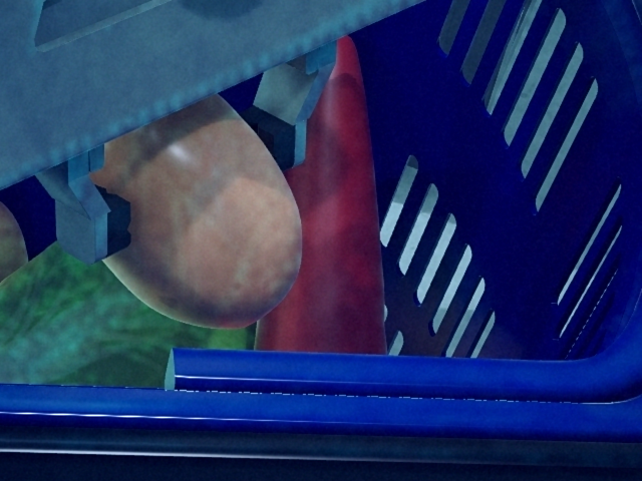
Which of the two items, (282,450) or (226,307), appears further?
(226,307)

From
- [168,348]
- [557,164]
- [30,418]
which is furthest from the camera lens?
[557,164]

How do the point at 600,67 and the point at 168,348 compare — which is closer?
the point at 600,67

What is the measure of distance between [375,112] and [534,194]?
0.336 feet

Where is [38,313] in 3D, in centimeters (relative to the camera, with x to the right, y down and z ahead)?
(-10.0, 2.6, 90.0)

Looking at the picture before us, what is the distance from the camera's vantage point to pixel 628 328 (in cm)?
68.4

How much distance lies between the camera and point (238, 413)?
2.100 ft

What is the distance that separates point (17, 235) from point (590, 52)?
0.240m

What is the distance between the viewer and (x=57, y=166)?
2.399 feet

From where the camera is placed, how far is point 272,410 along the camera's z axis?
25.31 inches

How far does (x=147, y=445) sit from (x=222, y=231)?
0.475ft

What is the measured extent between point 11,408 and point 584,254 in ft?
1.931

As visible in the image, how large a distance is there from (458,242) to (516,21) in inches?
3.58

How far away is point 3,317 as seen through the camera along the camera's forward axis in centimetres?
90.3

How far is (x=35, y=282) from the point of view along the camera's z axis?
35.90 inches

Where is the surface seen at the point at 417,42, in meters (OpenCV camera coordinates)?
(0.035, -0.071, 0.913)

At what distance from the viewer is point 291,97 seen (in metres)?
0.799

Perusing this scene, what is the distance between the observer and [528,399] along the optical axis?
0.663 meters

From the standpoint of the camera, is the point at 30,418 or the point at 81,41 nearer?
the point at 30,418

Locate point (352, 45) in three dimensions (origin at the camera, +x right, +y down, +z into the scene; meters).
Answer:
(0.011, -0.071, 0.921)

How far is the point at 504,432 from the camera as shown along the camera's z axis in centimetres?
65.3

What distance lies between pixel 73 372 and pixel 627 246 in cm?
22.4

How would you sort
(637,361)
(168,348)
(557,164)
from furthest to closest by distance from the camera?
(557,164) > (168,348) > (637,361)
